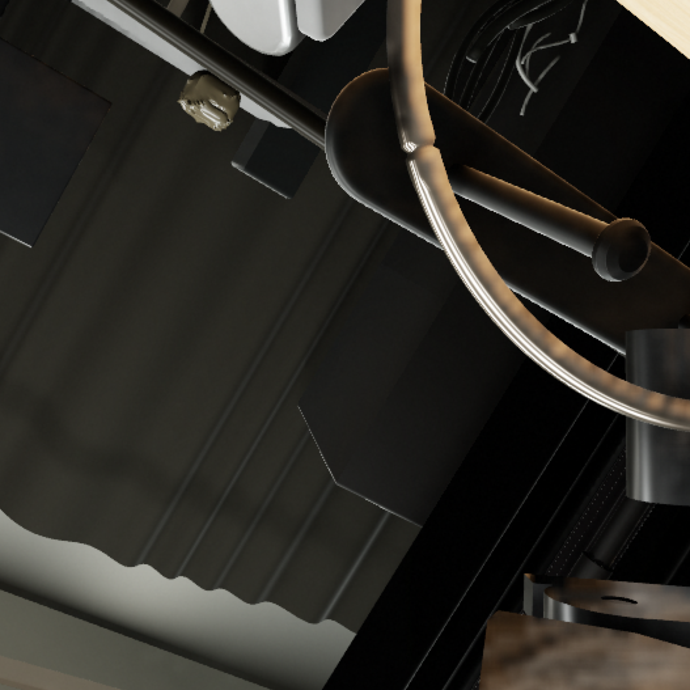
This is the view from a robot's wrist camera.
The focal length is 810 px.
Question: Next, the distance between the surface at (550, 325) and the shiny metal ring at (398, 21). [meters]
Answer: The estimated distance from the shiny metal ring at (398, 21) to the surface at (550, 325) is 1.55 meters.

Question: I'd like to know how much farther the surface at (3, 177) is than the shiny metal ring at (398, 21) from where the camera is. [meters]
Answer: The range offset of the surface at (3, 177) beyond the shiny metal ring at (398, 21) is 1.45 meters.

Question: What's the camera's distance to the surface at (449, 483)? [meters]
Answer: In camera coordinates, the surface at (449, 483) has a depth of 1.63 meters.

